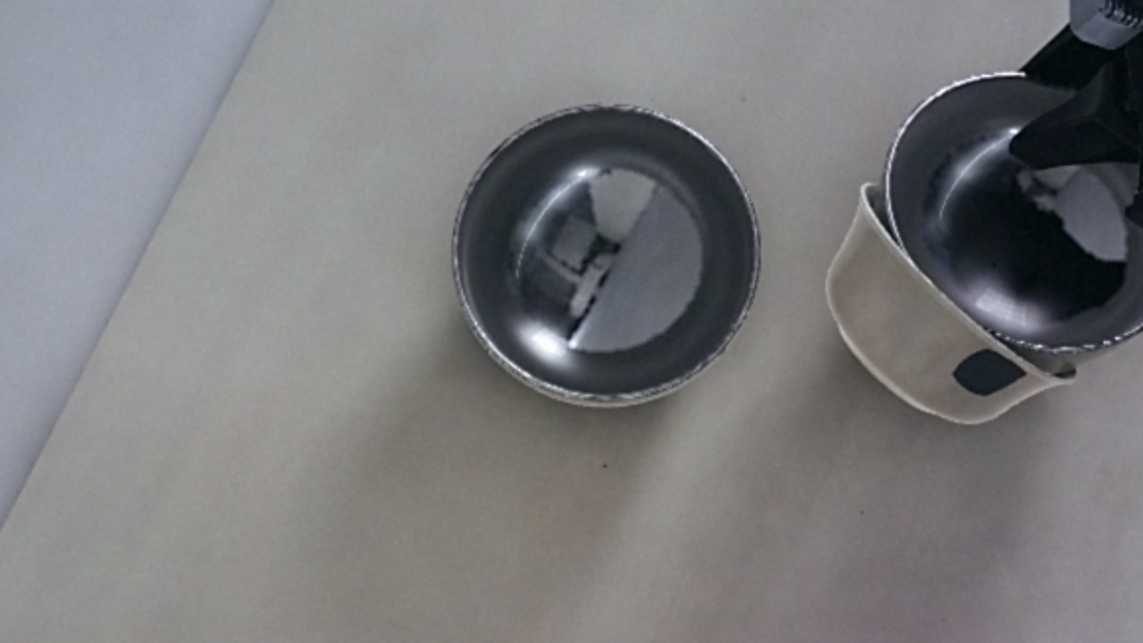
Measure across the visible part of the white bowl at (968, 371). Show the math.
Physical size ≈ 10.1 cm
Opposite edges: (841, 248), (1011, 406)
Size in pixels = √((1011 − 841)² + (406 − 248)²) = 232 px
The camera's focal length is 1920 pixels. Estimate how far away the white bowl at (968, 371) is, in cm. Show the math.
Depth = focal length × physical size / size in pixels = 1920 × 10.1 / 232 = 83.6 cm
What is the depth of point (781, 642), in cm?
89.1
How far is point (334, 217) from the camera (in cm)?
92.8
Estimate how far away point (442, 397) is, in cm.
91.2
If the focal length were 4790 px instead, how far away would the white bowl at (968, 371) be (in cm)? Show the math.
Depth = focal length × physical size / size in pixels = 4790 × 10.1 / 232 = 208.5 cm
